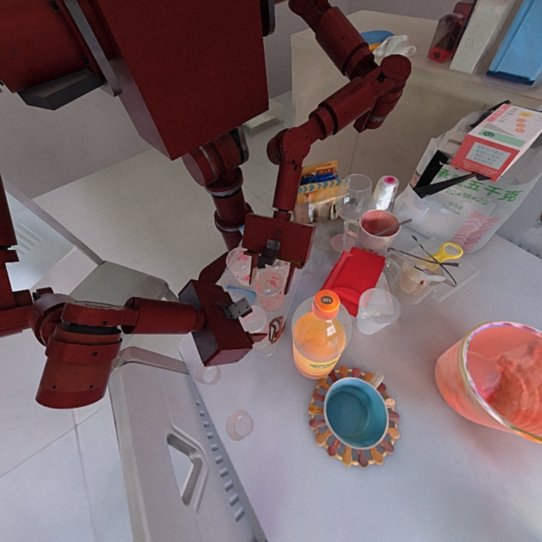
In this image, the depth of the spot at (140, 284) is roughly 107.9 cm.
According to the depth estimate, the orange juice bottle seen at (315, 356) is 33.8 cm from the camera.
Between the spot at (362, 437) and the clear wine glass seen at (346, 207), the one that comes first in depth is the spot at (362, 437).
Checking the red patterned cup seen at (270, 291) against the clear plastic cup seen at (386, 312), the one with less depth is the clear plastic cup.
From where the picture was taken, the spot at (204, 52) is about 44.3 cm away.
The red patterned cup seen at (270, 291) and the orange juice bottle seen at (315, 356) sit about 28.4 cm from each other.
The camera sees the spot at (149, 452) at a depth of 31.5 cm.
